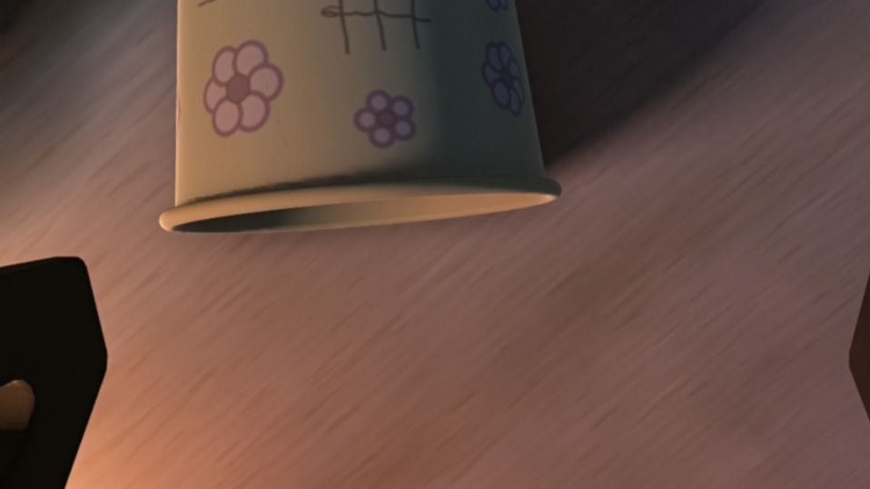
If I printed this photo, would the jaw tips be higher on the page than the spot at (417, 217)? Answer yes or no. No.
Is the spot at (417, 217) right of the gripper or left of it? Left, as far as I can tell.
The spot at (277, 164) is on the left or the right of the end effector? Looks like left.
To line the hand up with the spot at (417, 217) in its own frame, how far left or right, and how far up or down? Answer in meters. Shift 0.012 meters left and 0.032 meters down.
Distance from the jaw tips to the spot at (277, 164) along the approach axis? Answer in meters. Looks like 0.034 meters.
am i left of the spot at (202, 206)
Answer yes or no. no
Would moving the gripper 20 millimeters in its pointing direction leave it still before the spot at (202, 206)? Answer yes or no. yes
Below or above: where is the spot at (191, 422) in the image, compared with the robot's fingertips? In the image, the spot at (191, 422) is below the robot's fingertips.
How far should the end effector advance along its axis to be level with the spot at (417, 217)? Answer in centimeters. Around 8.9 centimeters forward.
